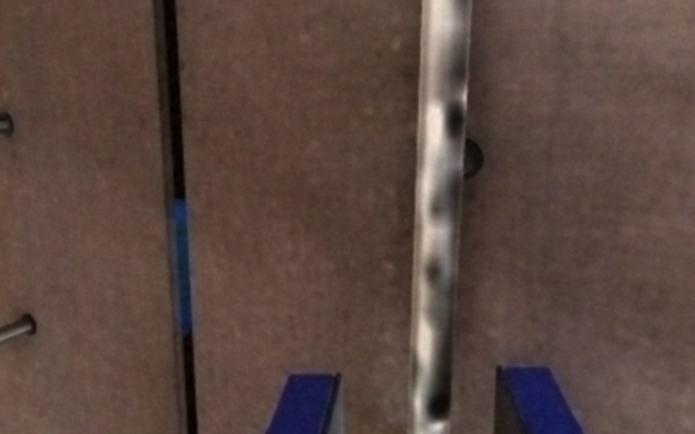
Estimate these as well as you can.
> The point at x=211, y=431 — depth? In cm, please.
17.8 cm
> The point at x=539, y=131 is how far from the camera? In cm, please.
8.9 cm
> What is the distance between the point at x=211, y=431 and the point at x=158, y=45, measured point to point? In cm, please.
14.8 cm
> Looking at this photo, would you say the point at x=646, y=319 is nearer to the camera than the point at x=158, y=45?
yes
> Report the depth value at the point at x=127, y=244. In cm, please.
17.3 cm
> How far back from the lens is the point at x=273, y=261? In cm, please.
14.2 cm
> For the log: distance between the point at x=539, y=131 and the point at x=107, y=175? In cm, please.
16.1 cm
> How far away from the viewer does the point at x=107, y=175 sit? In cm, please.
17.0 cm
